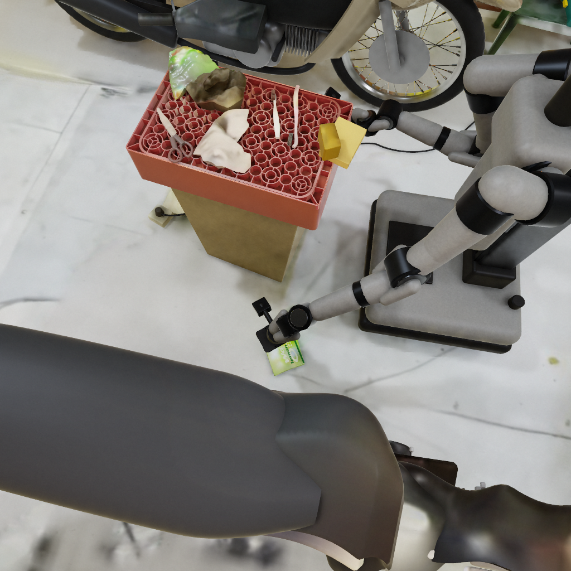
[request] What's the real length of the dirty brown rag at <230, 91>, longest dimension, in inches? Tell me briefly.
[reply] About 5.4 in.
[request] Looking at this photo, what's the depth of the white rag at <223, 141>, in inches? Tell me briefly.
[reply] That's 39.1 in.
